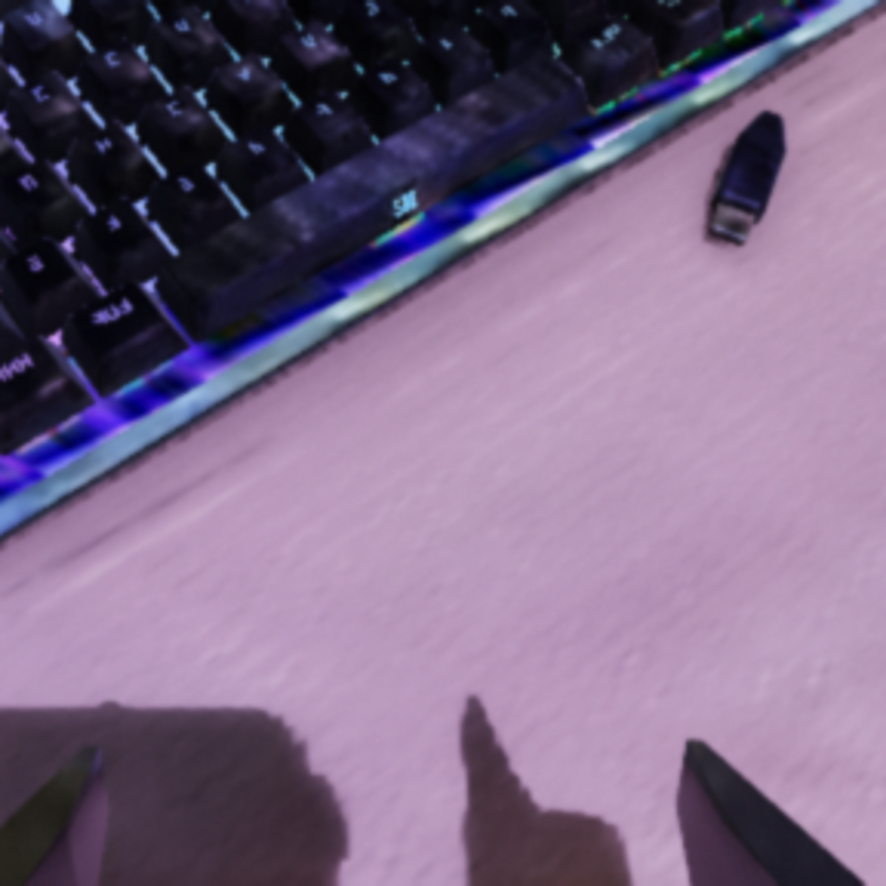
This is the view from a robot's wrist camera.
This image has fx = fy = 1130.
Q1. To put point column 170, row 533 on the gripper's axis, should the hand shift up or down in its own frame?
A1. down

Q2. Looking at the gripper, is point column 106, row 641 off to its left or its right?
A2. left

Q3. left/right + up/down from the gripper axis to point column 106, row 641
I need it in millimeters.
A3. left: 58, down: 47

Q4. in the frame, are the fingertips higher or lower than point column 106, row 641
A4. lower

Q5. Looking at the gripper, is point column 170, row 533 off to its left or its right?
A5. left

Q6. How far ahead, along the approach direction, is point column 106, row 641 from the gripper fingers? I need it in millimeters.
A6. 90

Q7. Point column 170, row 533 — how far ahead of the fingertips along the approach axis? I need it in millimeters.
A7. 111

